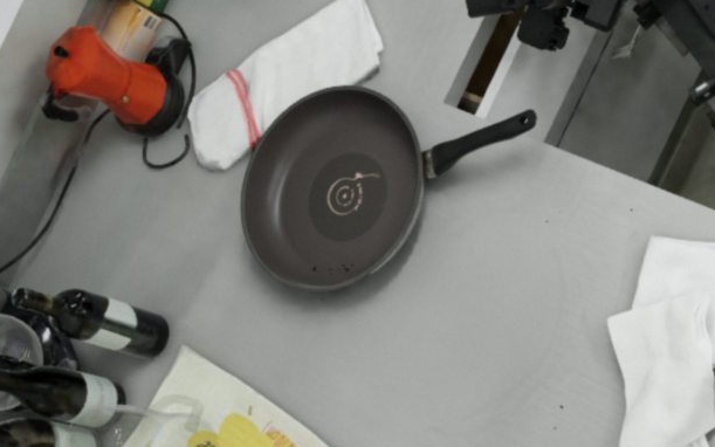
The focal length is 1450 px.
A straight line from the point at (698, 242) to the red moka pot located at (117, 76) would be 0.94 m long.
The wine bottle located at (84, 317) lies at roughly 2.12 m from the camera.
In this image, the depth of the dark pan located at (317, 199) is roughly 2.20 m.
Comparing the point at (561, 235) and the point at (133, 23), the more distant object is the point at (133, 23).
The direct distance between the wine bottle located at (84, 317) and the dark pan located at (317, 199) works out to 0.39 m.
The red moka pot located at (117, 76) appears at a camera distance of 2.26 m.
